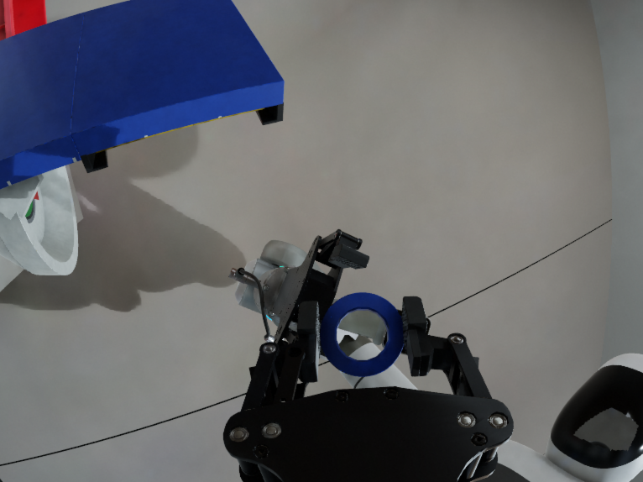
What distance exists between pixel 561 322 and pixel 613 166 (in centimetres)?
73.1

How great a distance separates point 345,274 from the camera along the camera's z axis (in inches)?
40.72

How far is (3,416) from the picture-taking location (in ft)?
2.466

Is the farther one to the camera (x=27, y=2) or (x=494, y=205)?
(x=494, y=205)

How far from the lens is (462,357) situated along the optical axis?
139mm

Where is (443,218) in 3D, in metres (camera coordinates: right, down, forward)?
(0.349, -0.063, 1.119)

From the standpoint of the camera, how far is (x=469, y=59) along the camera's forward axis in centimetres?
104.6

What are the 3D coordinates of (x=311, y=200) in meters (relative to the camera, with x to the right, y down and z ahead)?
(-0.025, -0.097, 0.958)

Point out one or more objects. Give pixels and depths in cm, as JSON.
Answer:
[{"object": "blue rectangular panel", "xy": [77, 81], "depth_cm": 17.0}, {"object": "ring", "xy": [331, 317], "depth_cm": 17.8}]

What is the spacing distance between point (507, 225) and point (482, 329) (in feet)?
1.200

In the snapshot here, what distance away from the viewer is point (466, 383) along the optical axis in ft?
0.425

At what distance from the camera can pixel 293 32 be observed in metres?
0.852

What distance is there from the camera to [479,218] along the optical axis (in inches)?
46.23

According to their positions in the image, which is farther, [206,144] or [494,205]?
[494,205]

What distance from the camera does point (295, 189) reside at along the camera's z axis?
938mm

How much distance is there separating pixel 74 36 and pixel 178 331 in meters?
0.799

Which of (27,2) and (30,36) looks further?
(27,2)

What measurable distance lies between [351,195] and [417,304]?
0.840 metres
